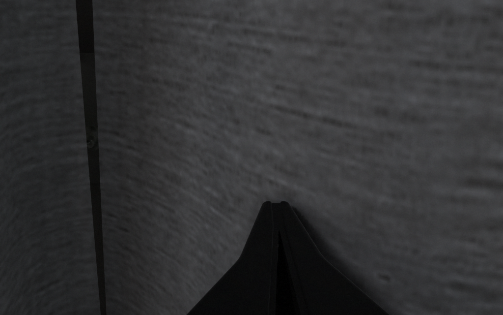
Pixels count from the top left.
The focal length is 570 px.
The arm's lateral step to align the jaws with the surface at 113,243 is 6 centimetres left.
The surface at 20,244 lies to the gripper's left.
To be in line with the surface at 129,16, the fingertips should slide 4 centimetres left.
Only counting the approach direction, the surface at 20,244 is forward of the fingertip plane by 5 centimetres.
